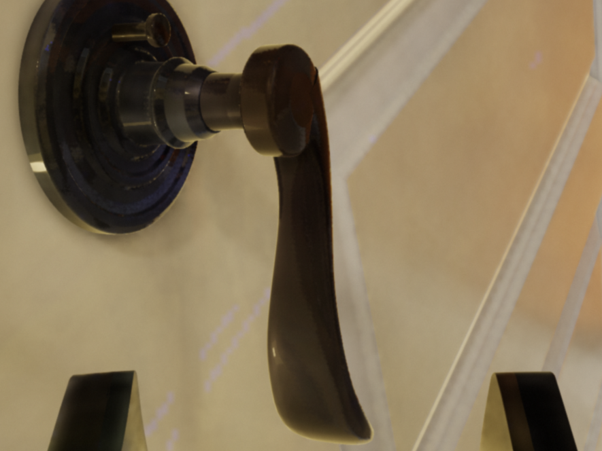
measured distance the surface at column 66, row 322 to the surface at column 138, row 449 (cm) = 12.5
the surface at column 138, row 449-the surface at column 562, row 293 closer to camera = surface at column 138, row 449
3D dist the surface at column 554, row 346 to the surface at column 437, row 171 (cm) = 37.0
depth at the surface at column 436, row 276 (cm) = 47.8
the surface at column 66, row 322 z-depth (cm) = 22.9
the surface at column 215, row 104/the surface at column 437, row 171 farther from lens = surface at column 437, row 171
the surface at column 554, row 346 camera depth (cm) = 78.7
